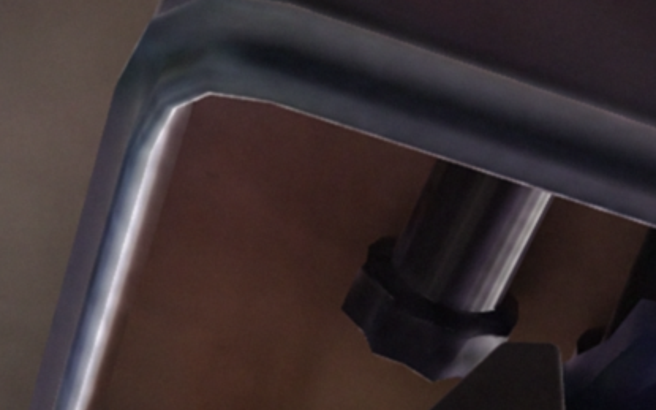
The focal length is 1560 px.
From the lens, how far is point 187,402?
20.1cm

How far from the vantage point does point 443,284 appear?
0.169 metres

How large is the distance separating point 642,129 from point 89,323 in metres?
0.044

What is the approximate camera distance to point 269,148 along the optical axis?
0.590 ft

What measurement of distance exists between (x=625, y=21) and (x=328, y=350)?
75 mm

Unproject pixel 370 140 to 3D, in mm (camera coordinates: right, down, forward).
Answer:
(5, -7, 178)

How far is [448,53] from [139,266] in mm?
81

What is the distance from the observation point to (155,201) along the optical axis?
0.600 ft

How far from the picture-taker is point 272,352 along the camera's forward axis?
0.196 metres

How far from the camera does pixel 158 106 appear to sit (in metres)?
0.108

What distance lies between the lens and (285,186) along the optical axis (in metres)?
0.182

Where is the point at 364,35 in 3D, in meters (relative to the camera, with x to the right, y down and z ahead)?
(0.003, -0.012, 0.113)

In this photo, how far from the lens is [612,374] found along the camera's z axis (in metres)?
0.099

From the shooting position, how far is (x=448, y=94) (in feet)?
0.371

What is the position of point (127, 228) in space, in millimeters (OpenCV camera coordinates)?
(-14, 2, 115)
